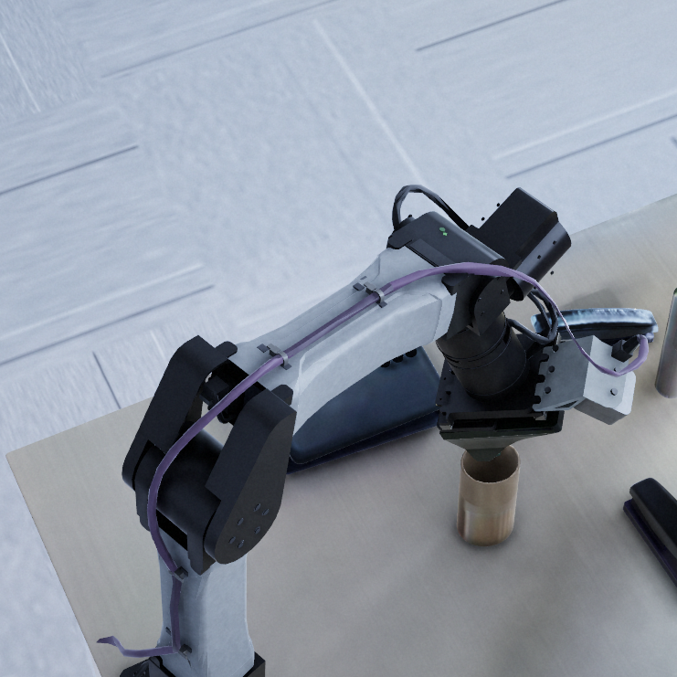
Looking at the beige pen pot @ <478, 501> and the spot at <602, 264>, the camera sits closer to the beige pen pot @ <478, 501>.
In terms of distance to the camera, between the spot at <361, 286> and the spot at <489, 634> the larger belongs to the spot at <489, 634>.
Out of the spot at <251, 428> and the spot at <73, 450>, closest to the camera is the spot at <251, 428>.
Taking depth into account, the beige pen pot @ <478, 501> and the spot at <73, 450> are 0.4 metres apart.
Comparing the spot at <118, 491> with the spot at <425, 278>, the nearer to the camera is the spot at <425, 278>.
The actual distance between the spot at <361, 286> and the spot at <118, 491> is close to 0.5 metres.
